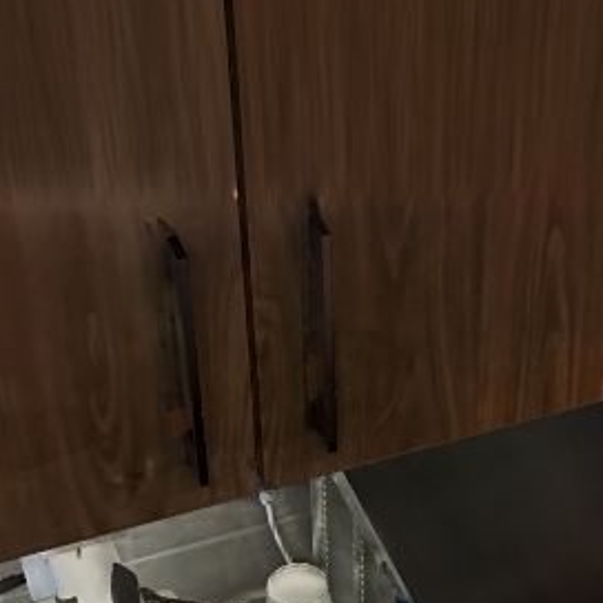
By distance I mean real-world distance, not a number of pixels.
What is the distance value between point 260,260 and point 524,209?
0.705ft

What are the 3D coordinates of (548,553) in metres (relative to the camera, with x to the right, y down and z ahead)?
(0.230, 0.233, 1.352)

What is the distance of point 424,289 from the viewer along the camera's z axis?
1140 millimetres

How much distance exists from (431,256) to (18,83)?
1.160 ft

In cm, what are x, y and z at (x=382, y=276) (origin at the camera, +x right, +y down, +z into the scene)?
(6.2, -2.0, 111.8)

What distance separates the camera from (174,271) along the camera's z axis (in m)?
1.037

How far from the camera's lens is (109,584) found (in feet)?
4.431

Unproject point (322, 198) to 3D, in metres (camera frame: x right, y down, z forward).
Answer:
(0.016, -0.075, 1.059)

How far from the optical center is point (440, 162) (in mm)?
1075

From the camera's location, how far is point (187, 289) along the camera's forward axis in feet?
3.372

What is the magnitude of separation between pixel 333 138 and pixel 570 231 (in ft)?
0.777

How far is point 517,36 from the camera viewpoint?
103.3cm

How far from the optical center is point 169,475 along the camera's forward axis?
1163 mm

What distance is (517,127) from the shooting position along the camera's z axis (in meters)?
1.080

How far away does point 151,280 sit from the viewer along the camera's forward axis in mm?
1052
